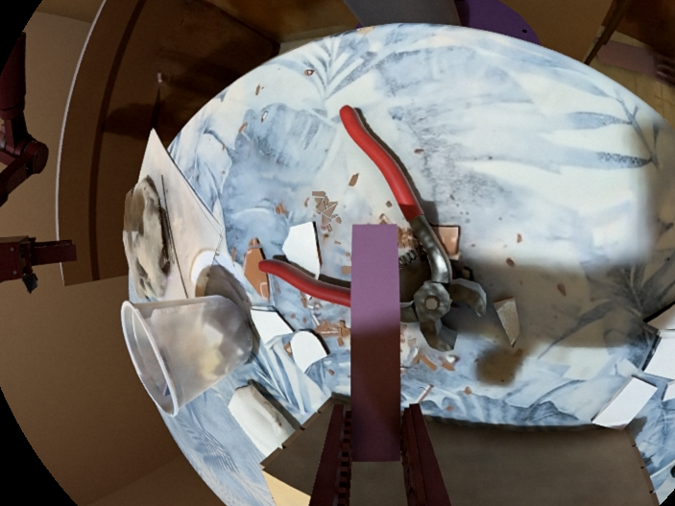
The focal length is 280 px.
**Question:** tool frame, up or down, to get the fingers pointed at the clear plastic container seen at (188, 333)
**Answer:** down

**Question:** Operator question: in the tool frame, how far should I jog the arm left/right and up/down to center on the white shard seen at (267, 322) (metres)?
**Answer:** left by 0.101 m, down by 0.035 m

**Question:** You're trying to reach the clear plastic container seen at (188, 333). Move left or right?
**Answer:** left

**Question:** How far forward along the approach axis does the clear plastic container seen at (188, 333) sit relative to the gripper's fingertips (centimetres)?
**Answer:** about 9.7 cm

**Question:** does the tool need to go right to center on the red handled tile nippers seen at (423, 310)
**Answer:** yes

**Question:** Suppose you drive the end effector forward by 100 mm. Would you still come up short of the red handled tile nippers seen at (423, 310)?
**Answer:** no

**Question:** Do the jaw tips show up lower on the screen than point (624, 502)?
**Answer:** no

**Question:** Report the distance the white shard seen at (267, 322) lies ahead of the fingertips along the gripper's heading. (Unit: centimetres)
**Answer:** about 15.0 cm

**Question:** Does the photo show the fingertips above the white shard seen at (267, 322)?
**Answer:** no

